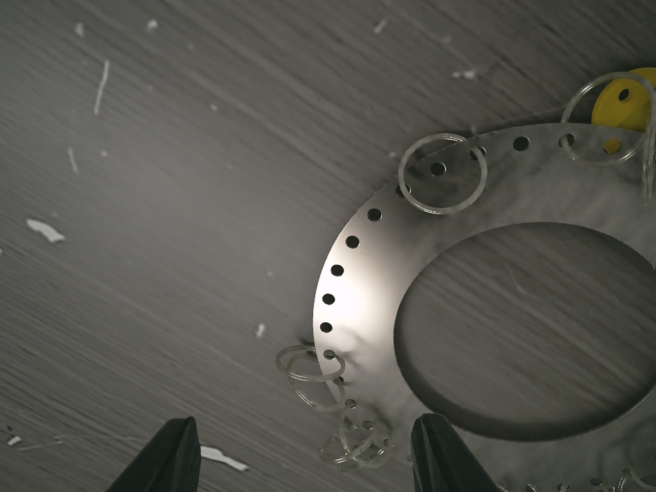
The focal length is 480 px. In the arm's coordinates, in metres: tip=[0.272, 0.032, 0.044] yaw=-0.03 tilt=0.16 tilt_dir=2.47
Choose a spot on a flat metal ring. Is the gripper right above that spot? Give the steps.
Flat metal ring: at (620, 192)
Spot straight below the gripper: (337, 283)
Gap right in the image ≈ 0.078 m
Gap up in the image ≈ 0.036 m
Image right, in the arm's axes = (cos(yaw), sin(yaw)) = (cos(-0.03), sin(-0.03)) = (1.000, -0.030)
Image up, in the arm's axes = (-sin(yaw), cos(yaw)) = (0.030, 1.000)
Move = gap right × image right + gap up × image up = 0.078 × (1.000, -0.030) + 0.036 × (0.030, 1.000) = (0.079, 0.034) m
Target = tip + move = (0.272, 0.032) + (0.079, 0.034) = (0.351, 0.066) m
Length of the move = √(0.079² + 0.034²) = 0.086 m
Lined up (within 0.02 m)? 0.086 ≥ 0.02, so no
